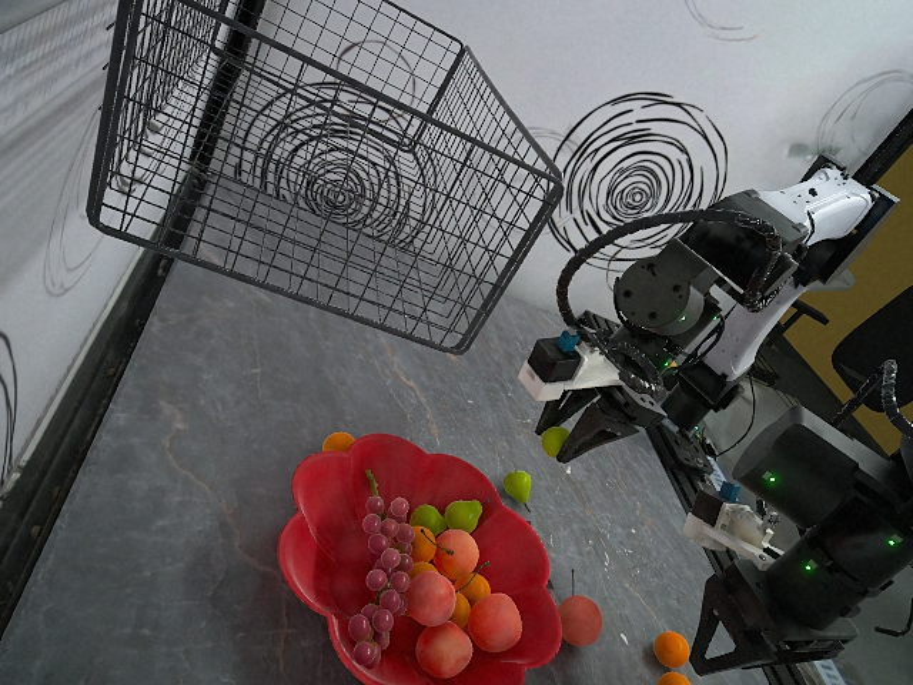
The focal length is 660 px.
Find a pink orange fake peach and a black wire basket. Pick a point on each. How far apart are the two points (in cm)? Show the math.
Pink orange fake peach: at (455, 555), depth ≈ 57.0 cm
Black wire basket: at (97, 196), depth ≈ 22.0 cm
Difference across the image ≈ 26.3 cm
Depth difference = 57.0 − 22.0 = 35.0 cm
Straight-line distance = √(difference across the image² + depth difference²) = √(26.3² + 35.0²) = 43.8 cm
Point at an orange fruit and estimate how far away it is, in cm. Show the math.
Position in the image: (672, 644)
Edge pixels: (653, 649), (689, 649)
Span in pixels = 689 − 653 = 36 px
Physical span ≈ 3.3 cm
Depth = focal length × physical span / span in pixels = 660 × 3.3 / 36 = 60.5 cm
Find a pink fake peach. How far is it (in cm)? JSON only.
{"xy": [427, 598], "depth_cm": 49.4}
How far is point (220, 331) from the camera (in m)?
0.701
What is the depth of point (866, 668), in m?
0.804
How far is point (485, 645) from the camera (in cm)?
51.8
